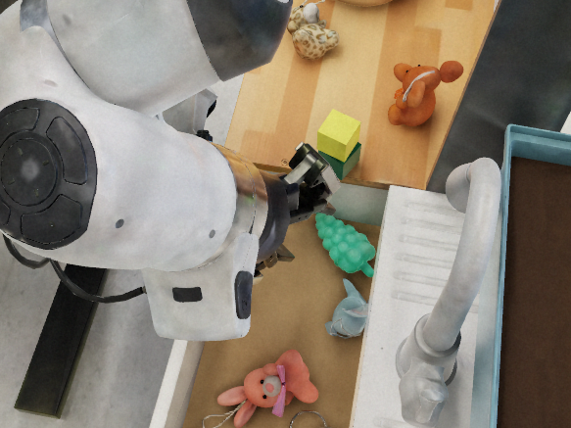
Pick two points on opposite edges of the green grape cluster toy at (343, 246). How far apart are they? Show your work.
Physical size ~ 4.1 cm
Edge pixels: (335, 263), (353, 228)
Size in pixels = sqrt((353 - 335)**2 + (263 - 228)**2) = 39 px
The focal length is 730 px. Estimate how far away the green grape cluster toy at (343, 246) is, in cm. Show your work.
Depth = focal length * physical size / size in pixels = 730 * 4.1 / 39 = 76.7 cm
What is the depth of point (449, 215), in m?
0.673
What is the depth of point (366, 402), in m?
0.587
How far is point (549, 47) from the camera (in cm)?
49.4
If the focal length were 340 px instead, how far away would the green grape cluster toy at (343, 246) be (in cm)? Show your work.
Depth = focal length * physical size / size in pixels = 340 * 4.1 / 39 = 35.7 cm
